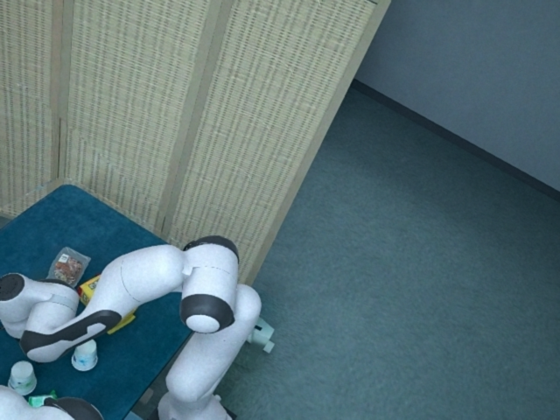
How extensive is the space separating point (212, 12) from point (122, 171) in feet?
2.873

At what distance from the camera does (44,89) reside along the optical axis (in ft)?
7.266

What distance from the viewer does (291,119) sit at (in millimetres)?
2109

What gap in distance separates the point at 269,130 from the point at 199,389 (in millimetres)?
1114

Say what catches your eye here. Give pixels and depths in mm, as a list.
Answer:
- bagged bread (71, 269): 1804 mm

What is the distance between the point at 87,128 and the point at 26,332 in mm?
1270

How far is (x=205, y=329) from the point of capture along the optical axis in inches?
44.15

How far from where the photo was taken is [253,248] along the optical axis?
8.639 feet

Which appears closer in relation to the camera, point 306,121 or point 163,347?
point 163,347

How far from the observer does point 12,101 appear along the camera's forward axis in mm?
2271

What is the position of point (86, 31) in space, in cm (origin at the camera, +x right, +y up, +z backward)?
(-68.6, 63.1, -200.8)

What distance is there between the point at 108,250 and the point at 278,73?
85.7 centimetres

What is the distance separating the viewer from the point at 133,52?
204.2cm

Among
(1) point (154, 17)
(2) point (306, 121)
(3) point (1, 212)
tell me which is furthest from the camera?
(3) point (1, 212)

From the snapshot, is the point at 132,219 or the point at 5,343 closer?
the point at 5,343

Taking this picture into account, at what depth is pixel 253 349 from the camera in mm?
2571

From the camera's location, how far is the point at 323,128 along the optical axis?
209.7 cm

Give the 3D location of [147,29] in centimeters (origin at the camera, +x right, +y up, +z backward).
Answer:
(-46.0, 62.8, -197.0)
